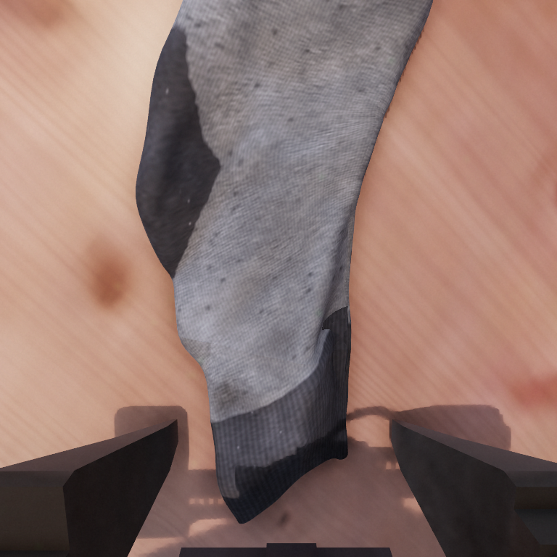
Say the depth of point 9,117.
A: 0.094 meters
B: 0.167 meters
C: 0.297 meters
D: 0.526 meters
B
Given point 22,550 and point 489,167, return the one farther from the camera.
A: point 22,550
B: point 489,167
B
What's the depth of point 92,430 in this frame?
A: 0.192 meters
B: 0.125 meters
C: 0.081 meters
A
